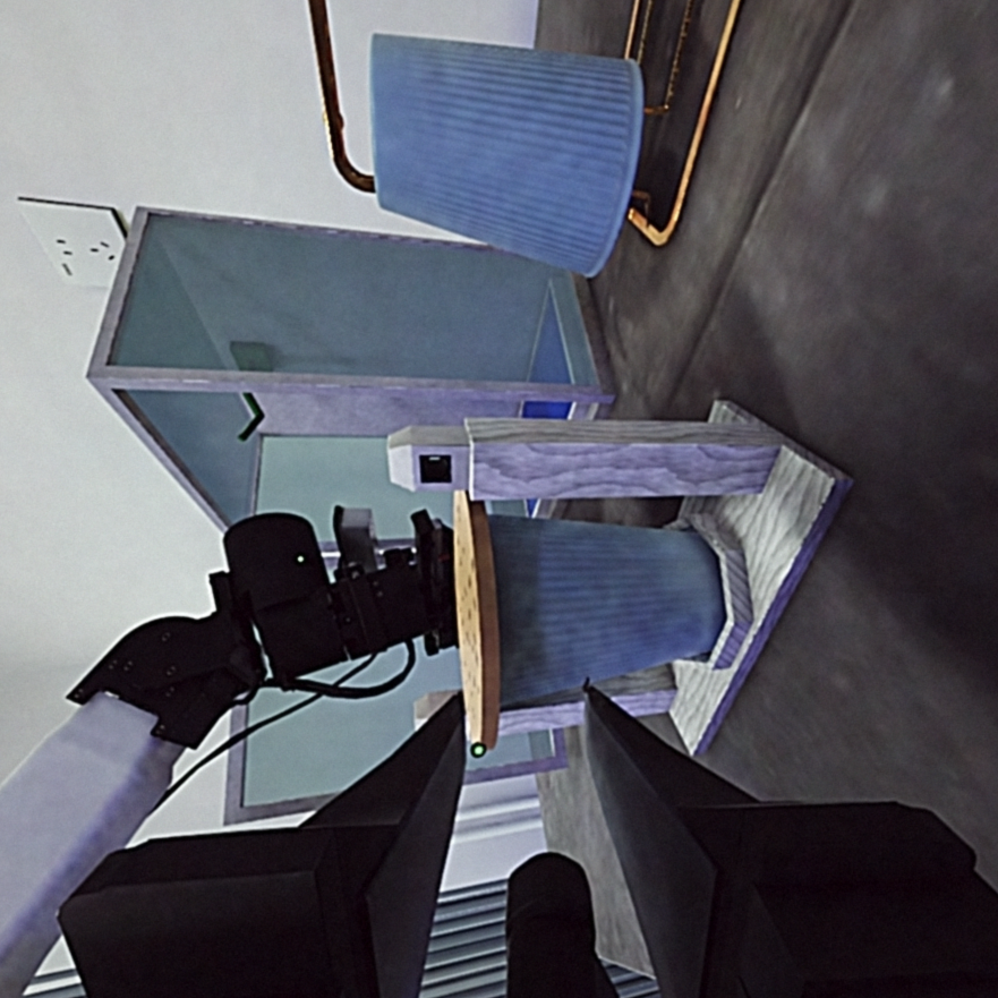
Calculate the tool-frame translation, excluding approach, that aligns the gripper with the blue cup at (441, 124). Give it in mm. 26 to the left, 188 up
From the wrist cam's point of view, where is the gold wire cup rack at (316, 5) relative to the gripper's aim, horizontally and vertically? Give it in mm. 80 to the left, 246 up
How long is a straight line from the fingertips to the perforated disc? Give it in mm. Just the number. 19
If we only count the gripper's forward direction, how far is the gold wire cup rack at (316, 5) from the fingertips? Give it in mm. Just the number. 152
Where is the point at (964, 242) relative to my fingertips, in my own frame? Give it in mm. 113 to the right, 121 up, 13 forward
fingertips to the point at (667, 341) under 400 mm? yes
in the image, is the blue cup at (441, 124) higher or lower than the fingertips higher
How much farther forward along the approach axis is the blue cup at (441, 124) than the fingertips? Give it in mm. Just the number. 113
